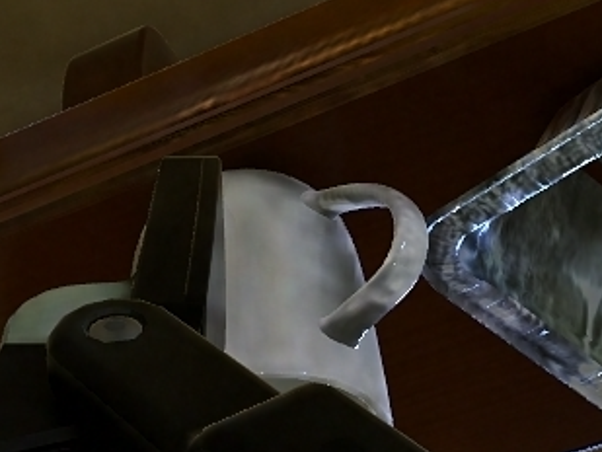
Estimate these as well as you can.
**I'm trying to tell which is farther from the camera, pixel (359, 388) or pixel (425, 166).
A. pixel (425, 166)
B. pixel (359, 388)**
A.

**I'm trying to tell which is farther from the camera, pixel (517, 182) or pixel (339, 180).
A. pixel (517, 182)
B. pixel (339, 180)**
B.

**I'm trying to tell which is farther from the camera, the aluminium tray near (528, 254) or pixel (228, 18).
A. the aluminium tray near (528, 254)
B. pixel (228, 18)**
B.

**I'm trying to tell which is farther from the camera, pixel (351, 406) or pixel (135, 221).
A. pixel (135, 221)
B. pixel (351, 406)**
A.

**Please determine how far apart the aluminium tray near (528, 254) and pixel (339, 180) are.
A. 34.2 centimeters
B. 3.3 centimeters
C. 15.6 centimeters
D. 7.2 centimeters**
D.

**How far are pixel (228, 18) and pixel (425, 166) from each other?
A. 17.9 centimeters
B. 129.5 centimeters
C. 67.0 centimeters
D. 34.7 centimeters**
A.

